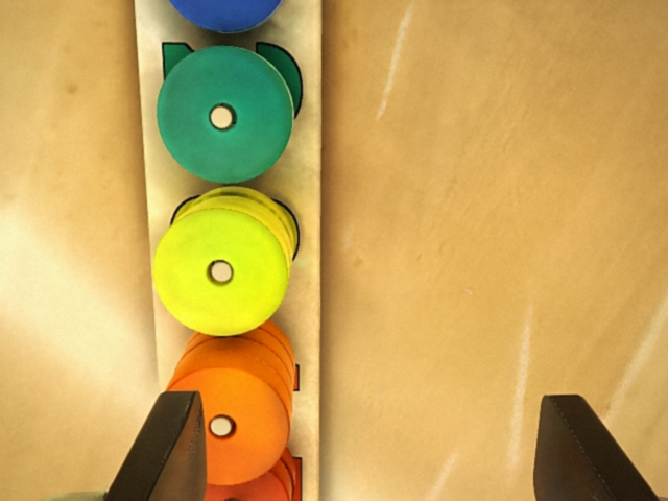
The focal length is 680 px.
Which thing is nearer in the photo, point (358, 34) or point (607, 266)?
point (358, 34)

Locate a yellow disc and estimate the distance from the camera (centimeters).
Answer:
(251, 292), 18.6 centimeters

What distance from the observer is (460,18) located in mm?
209

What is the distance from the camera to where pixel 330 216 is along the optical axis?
225mm

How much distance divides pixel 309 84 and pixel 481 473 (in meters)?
0.15

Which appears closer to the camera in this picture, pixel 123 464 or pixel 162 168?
pixel 123 464

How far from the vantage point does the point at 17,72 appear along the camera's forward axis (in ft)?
0.69

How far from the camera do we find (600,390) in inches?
9.59

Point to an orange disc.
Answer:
[215,346]

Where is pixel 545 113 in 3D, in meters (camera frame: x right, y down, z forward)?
(0.067, -0.044, 0.217)

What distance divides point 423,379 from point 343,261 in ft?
0.17

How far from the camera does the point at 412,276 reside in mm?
231

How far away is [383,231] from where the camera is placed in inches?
8.91

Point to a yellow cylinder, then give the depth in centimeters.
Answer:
(261, 197), 20.4 centimeters

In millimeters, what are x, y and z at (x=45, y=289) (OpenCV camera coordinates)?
(-97, 13, 229)

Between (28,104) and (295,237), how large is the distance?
9.3cm

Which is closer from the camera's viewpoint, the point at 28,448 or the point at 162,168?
the point at 162,168

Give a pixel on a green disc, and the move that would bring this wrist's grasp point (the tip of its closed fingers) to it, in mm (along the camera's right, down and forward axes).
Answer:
(195, 87), offset (-43, -77, 50)

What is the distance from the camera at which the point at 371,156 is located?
22.0 centimetres

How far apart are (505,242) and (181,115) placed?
11.4 cm

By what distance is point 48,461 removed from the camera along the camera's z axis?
0.810 ft
